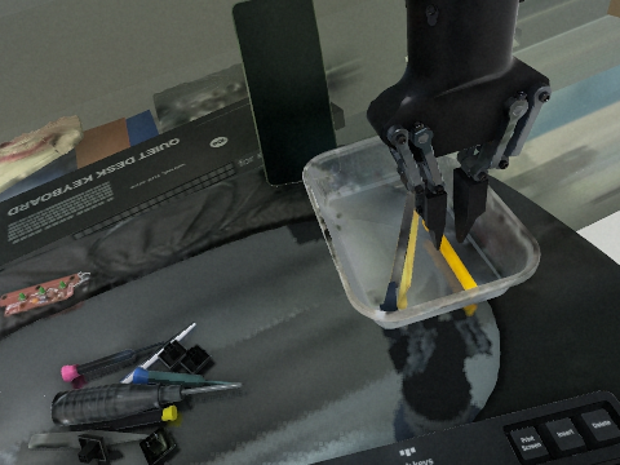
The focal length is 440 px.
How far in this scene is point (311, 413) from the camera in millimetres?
263

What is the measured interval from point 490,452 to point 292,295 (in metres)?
0.163

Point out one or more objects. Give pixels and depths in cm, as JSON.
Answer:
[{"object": "lone black keycap", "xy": [160, 438], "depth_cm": 26.6}, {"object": "black screwdriver", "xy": [107, 402], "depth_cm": 26.9}, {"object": "red brown circuit board", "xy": [32, 300], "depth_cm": 36.0}, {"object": "yellow grey utility knife", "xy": [408, 235], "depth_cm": 33.5}]

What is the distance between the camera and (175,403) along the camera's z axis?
282 mm

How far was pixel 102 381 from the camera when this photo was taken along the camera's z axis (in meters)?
0.303

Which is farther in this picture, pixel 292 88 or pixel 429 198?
pixel 292 88

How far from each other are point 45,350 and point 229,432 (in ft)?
0.565

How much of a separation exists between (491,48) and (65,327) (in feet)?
1.155

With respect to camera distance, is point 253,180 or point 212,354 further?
point 253,180

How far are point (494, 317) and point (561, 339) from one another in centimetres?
3.9

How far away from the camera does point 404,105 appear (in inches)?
8.73

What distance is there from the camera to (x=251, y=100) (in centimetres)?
39.1

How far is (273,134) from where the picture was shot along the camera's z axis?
399mm

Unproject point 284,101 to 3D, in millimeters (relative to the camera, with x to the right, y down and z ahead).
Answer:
(-23, -118, 391)

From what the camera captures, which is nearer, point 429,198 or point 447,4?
point 447,4

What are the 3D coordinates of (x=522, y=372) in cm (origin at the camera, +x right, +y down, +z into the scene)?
(12.2, 8.1, 25.5)

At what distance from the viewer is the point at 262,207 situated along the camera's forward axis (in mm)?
400

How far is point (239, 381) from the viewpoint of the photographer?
0.938 feet
